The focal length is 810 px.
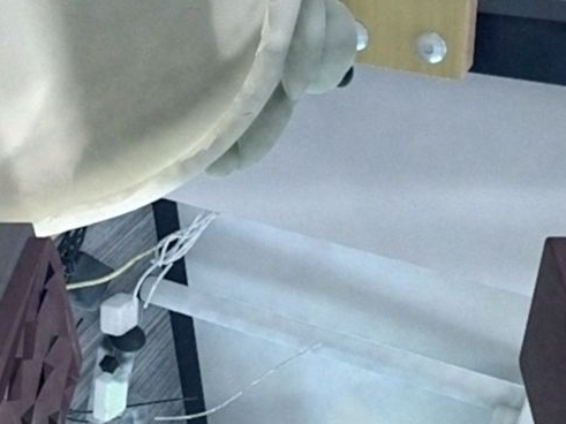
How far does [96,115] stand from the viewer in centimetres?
19.5

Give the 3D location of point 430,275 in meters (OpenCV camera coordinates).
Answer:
(0.240, 0.102, 1.316)

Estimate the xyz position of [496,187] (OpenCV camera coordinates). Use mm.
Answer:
(100, -12, 377)

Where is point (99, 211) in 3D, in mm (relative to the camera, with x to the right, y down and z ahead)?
(-37, 0, 168)

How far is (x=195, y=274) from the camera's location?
159.3 cm

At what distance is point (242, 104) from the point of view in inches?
6.38

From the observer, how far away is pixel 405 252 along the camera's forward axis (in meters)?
0.42

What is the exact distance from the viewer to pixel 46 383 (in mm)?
78

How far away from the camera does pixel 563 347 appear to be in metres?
0.07

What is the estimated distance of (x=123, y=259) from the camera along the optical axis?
1.49 meters

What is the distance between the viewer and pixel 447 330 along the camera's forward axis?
1363 millimetres

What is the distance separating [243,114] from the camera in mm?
163
